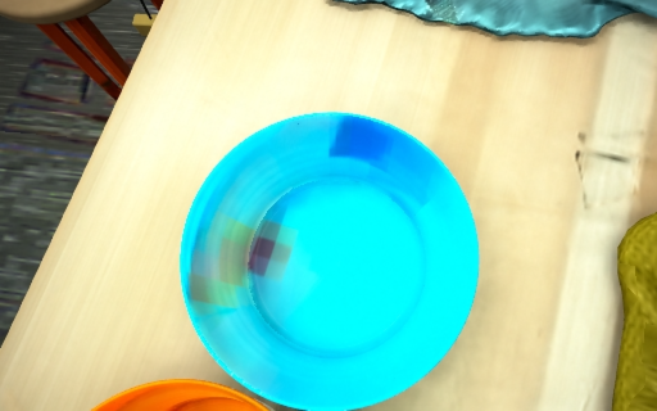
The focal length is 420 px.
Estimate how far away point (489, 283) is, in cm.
20.8
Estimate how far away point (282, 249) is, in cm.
21.6
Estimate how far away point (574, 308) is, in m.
0.202
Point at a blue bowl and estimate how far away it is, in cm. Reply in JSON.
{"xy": [298, 218], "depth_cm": 21.9}
